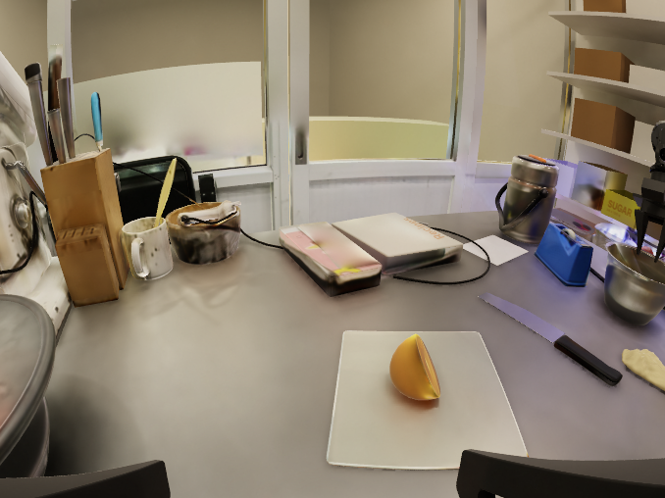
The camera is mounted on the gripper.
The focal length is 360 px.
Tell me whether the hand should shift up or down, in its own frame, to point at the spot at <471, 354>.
down

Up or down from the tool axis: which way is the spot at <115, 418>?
down

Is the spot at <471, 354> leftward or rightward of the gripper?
right

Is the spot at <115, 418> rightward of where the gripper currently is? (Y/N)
N

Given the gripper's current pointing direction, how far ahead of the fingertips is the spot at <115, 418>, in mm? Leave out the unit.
231

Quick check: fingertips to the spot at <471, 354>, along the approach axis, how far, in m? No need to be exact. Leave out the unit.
0.32

